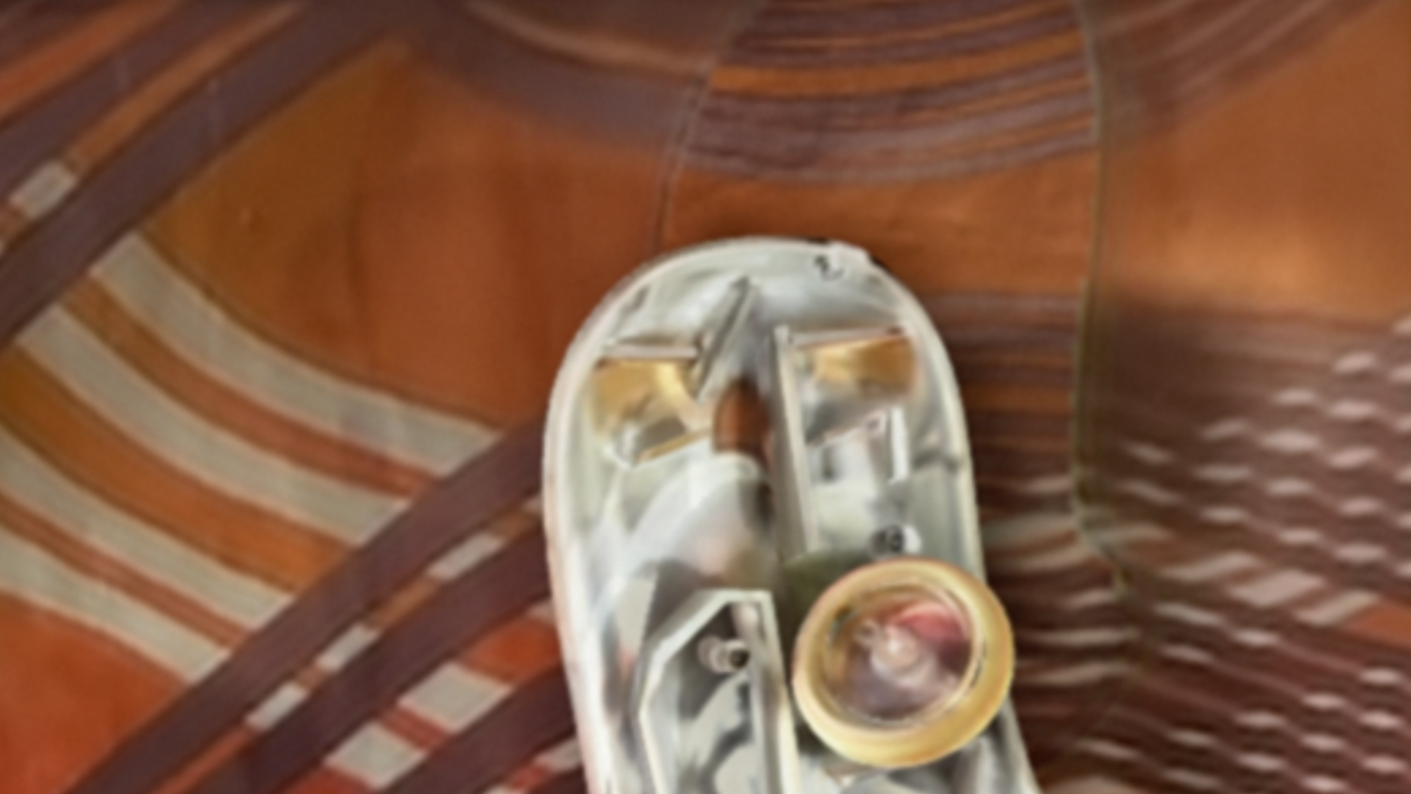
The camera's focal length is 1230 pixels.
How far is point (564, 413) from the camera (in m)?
0.128
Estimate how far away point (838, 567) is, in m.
0.154
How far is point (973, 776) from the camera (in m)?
0.145
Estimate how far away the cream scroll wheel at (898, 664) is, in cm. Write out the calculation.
Real span ≈ 2.6 cm
Edges: (823, 740), (981, 582)
Span in the image = √((981 − 823)² + (740 − 582)²) = 223 px
Distance = focal length × real span / span in the image = 1230 × 2.6 / 223 = 14.3 cm
